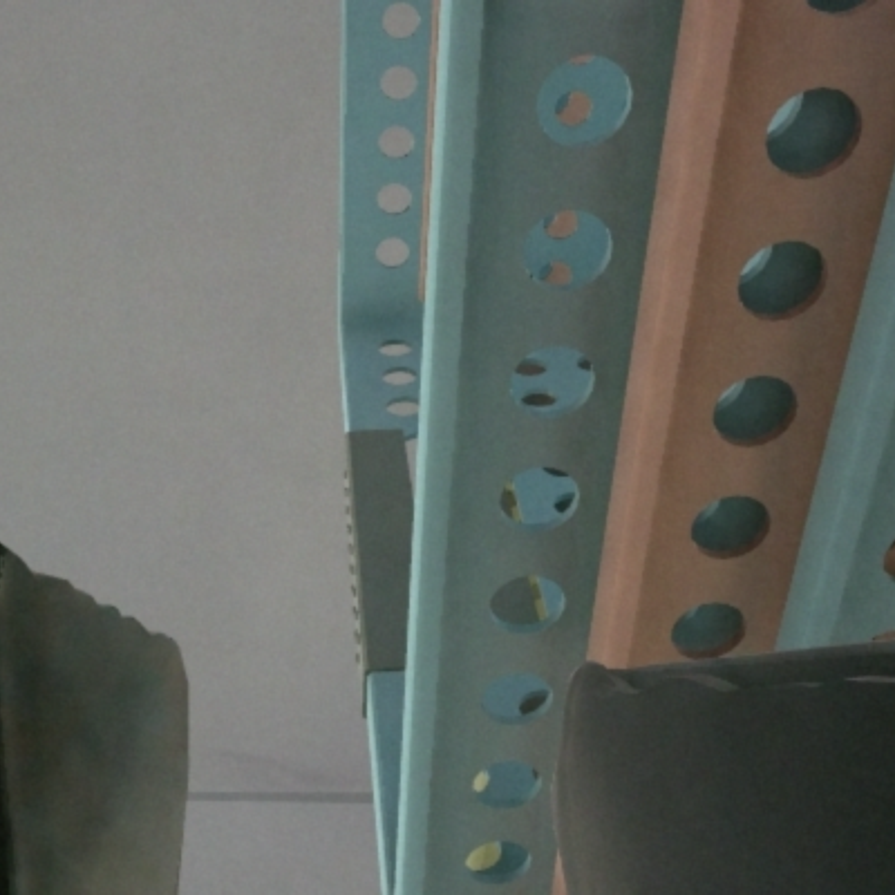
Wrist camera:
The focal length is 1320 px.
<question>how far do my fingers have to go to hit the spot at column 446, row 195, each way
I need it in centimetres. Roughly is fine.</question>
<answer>1 cm right, 1 cm up and 5 cm forward in the hand's frame.</answer>
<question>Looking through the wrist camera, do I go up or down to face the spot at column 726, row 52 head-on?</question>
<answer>Go up to aim at the spot at column 726, row 52.</answer>
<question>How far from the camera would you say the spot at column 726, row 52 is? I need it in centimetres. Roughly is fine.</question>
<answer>That's 11 cm.</answer>
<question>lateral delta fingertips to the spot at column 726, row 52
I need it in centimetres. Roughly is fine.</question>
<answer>Around 3 cm right.</answer>
